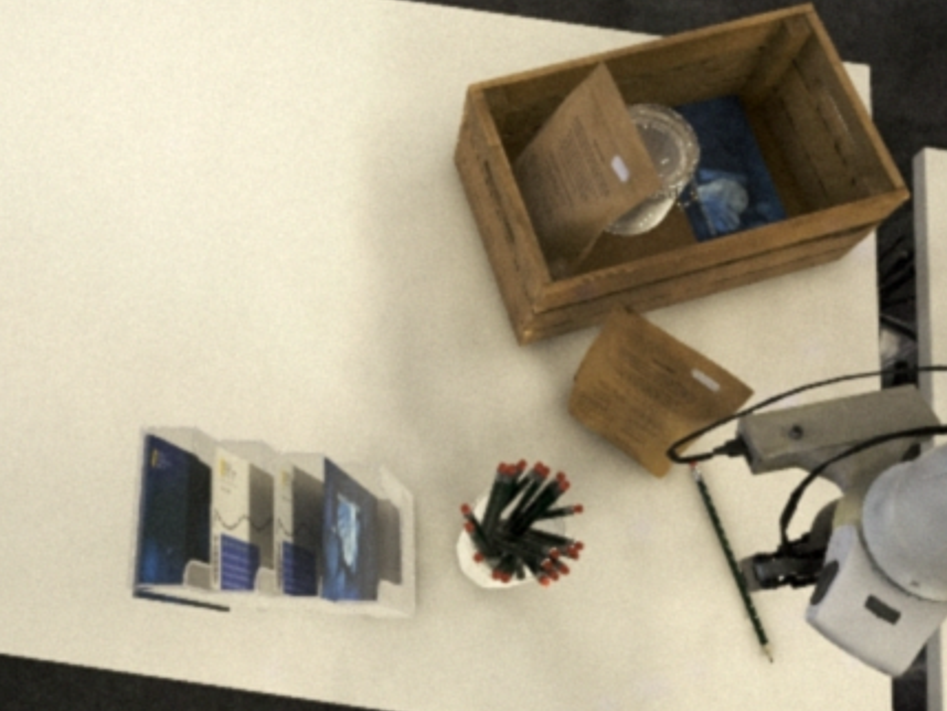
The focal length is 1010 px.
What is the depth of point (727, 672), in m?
0.897
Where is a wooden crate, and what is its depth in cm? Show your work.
Position in the image: (844, 179)
Endpoints: (474, 221), (868, 114)
Apparent size = √((868 - 474)² + (221 - 114)²) = 408 px
Actual size ≈ 38.0 cm
Distance = focal length × actual size / apparent size = 1010 × 38.0 / 408 = 94.1 cm
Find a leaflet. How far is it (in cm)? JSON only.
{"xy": [352, 508], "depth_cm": 83.7}
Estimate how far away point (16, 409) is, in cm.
95.6
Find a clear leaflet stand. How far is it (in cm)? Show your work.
Position in the image: (400, 588)
Endpoints: (269, 611), (282, 452)
Apparent size = √((282 - 269)² + (611 - 452)²) = 160 px
Actual size ≈ 12.5 cm
Distance = focal length × actual size / apparent size = 1010 × 12.5 / 160 = 78.9 cm
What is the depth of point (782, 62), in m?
1.016
